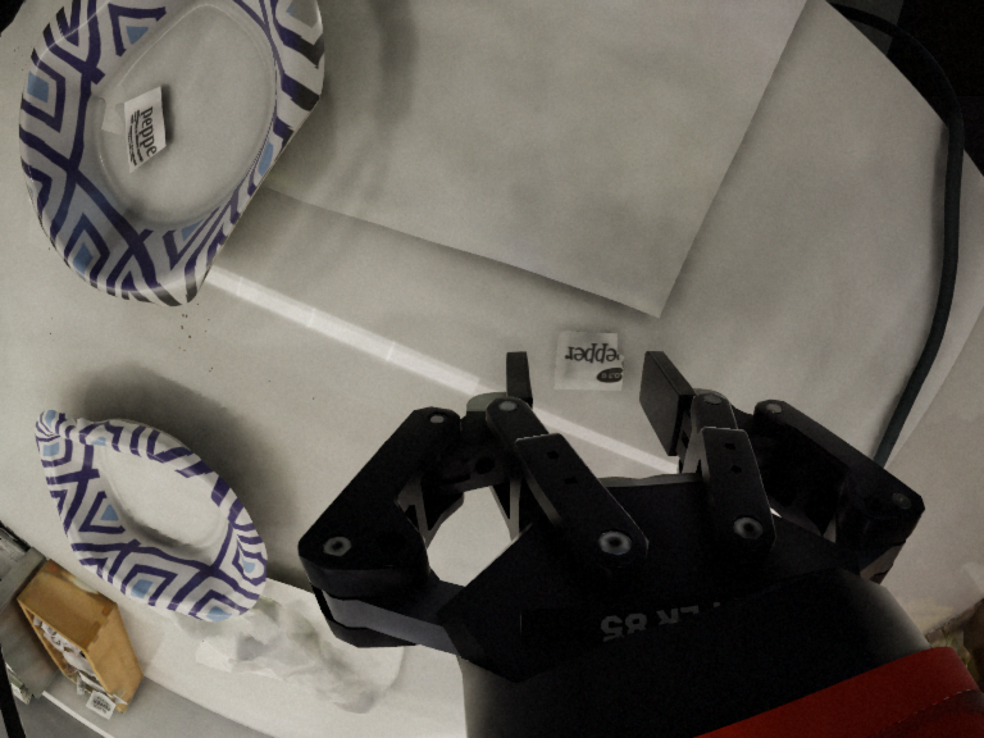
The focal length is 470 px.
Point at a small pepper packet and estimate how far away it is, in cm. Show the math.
Location: (592, 350)
Edges: (556, 359), (621, 361)
Apparent size = √((621 − 556)² + (361 − 359)²) = 65 px
Physical size ≈ 2.6 cm
Depth = focal length × physical size ÷ apparent size = 470 × 2.6 ÷ 65 = 18.8 cm
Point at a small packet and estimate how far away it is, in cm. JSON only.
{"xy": [150, 139], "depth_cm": 14.1}
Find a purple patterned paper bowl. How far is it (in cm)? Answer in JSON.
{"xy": [121, 479], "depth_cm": 22.4}
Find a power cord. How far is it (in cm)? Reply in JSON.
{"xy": [938, 319], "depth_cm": 16.3}
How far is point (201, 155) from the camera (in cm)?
15.2
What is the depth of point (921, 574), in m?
0.258
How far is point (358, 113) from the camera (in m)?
0.148
